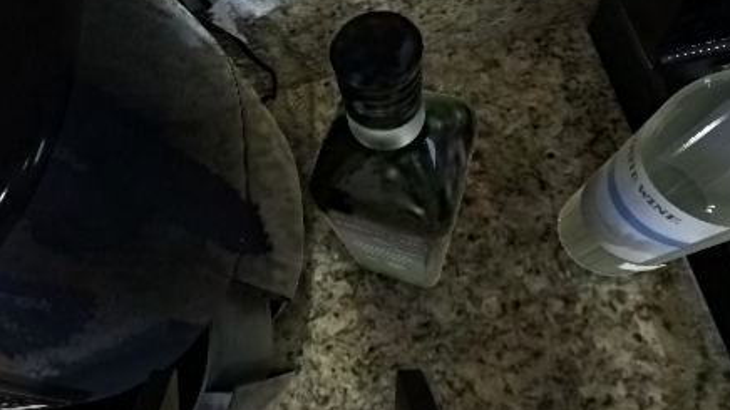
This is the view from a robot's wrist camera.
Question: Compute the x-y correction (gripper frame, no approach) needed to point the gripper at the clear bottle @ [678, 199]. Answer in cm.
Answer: Go 18.8 cm right and 2.4 cm up.

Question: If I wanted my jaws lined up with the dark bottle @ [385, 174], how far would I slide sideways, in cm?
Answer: Approximately 4.3 cm right.

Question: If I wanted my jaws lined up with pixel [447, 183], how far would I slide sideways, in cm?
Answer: Approximately 7.2 cm right.

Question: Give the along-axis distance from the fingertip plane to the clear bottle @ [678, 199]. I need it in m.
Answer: About 0.108 m along the axis.

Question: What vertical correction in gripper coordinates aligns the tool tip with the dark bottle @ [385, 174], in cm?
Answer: You'd move 4.1 cm up.

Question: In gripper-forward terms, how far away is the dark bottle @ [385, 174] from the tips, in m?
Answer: 0.089 m.

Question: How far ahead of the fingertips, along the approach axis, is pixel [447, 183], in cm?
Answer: Approx. 9.4 cm.

